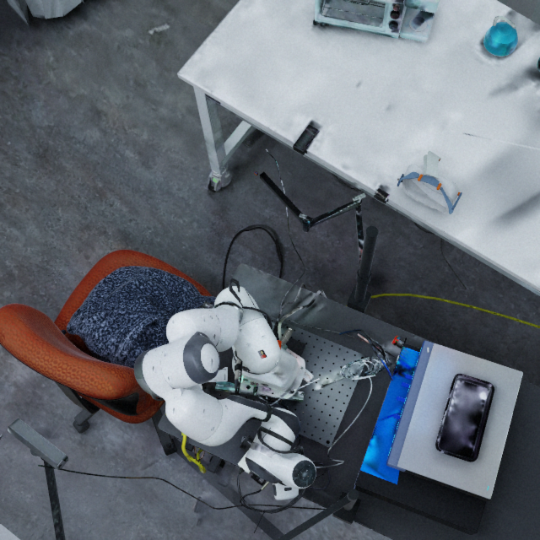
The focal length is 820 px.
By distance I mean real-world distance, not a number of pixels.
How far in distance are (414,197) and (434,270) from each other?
2.710ft

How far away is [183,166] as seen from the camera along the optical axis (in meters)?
3.657

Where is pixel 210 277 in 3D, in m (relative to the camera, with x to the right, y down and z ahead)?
(-0.252, 0.030, 3.452)

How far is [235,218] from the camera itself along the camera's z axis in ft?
11.652

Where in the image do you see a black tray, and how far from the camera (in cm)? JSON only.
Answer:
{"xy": [465, 405], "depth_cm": 233.2}

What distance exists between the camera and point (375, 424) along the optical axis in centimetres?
245.2

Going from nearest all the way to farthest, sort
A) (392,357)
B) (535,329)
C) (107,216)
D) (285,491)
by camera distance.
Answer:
1. (285,491)
2. (392,357)
3. (535,329)
4. (107,216)

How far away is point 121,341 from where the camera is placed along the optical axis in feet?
8.603

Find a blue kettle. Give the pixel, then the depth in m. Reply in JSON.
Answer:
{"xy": [500, 34], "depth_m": 2.824}

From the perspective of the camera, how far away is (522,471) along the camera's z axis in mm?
2386

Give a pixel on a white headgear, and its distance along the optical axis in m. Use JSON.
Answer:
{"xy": [432, 193], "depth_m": 2.595}

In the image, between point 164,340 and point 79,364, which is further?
point 164,340

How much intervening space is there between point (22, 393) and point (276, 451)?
159.8cm

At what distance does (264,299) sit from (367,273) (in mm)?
402

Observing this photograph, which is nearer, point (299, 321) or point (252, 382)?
point (252, 382)

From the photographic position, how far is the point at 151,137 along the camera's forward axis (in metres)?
3.721

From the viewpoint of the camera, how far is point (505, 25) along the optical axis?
2835 mm

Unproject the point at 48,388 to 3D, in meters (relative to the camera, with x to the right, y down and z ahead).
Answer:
(-0.895, 0.479, 3.295)

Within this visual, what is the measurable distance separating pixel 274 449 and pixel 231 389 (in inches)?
17.14

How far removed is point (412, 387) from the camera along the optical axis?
2364 millimetres
